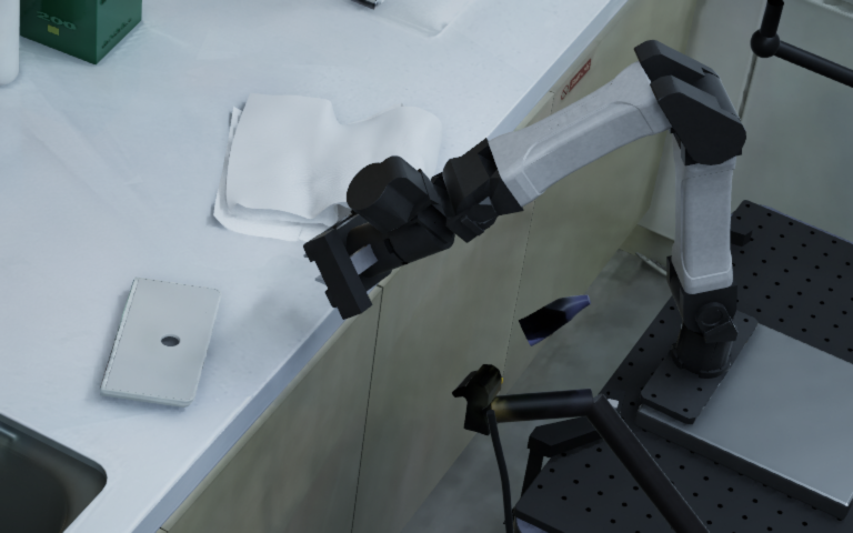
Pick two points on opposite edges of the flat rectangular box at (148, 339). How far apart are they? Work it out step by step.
Actual size: about 10.2 cm
Endpoints: (117, 331), (206, 354)
Size in the image = sqrt((206 - 117)^2 + (354 - 331)^2) = 92 px
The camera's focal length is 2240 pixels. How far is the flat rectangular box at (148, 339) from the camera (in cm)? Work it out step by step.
Depth = focal length * actual size / size in the image = 2240 * 10.2 / 92 = 248.3 cm
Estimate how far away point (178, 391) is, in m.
2.383
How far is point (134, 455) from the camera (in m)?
2.341
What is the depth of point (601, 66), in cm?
319.2
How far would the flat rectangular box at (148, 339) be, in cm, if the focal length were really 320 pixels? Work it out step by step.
Depth = focal length * actual size / size in the image = 320 * 10.2 / 92 = 35.5 cm
